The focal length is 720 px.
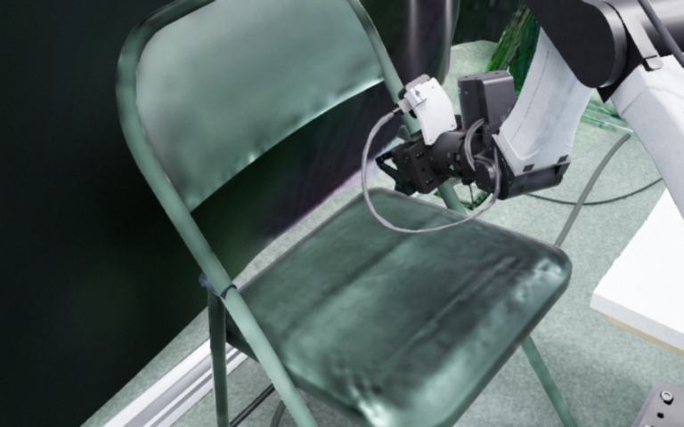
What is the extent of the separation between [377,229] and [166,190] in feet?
1.171

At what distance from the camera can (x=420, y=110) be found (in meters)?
0.881

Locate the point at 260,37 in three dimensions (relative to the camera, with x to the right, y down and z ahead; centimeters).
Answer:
(-10.3, -22.2, 90.7)

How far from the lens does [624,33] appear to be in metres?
0.509

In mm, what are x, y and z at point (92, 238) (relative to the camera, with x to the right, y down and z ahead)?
(-382, 39, 1099)

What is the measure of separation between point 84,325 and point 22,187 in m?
0.288

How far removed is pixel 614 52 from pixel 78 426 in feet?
3.578

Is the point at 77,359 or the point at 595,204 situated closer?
the point at 77,359

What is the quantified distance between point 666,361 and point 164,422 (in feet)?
3.118

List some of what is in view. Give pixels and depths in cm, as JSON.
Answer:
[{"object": "folding chair", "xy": [360, 328], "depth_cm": 90.0}]

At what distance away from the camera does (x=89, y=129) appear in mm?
1020

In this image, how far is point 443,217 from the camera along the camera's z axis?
1.069 metres

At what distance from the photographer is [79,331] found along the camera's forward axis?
3.819 ft

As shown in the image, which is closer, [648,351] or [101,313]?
[101,313]

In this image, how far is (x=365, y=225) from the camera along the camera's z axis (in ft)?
3.508

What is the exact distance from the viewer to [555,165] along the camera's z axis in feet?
2.432

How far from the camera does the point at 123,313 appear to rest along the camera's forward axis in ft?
4.030

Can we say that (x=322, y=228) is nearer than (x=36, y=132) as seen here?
No
